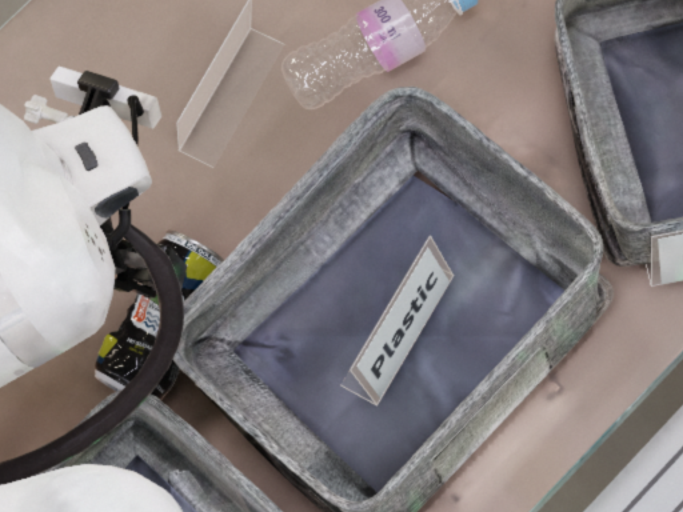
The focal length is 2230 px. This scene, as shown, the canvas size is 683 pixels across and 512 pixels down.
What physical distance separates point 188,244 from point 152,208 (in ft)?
0.28

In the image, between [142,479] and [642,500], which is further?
[642,500]

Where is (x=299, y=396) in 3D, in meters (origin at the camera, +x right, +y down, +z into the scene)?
(-0.033, 0.111, 1.759)

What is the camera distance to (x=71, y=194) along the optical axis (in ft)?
4.56

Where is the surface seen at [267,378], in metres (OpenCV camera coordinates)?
(-0.059, 0.096, 1.766)

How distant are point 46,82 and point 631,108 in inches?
19.13

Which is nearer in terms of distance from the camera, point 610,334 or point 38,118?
point 38,118

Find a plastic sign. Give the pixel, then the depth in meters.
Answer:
[375,366], 1.715 meters

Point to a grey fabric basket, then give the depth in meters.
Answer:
(276,352), 1.771 meters

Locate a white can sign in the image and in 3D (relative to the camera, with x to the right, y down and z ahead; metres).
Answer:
[668, 266], at (0.255, 0.008, 1.738)

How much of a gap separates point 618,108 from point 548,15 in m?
0.10

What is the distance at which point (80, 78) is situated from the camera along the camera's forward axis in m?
1.56

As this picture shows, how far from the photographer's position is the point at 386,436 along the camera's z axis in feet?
5.72

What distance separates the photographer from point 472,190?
1.79 meters

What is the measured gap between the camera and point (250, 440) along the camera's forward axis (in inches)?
68.96

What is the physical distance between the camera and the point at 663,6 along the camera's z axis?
71.54 inches

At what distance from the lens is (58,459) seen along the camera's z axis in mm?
1545

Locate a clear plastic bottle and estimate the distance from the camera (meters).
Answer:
[390, 35], 1.794 meters

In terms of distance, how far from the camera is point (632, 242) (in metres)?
1.72

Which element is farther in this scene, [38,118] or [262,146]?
[262,146]
